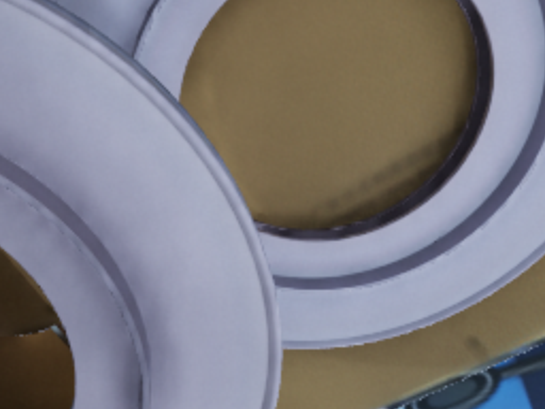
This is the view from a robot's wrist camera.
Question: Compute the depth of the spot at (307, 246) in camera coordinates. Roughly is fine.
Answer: The camera is 23 cm from the spot at (307, 246).

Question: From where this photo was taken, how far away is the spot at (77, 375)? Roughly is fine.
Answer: Roughly 14 cm.

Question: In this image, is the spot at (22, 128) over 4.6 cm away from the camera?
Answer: Yes

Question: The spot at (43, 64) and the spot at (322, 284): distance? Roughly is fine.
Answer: The distance is about 15 cm.

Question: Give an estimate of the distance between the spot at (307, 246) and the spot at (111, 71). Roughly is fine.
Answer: It's about 14 cm.

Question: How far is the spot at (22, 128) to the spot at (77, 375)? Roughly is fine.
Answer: Somewhere around 6 cm.

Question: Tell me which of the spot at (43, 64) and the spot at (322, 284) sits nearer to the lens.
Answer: The nearer one is the spot at (43, 64).

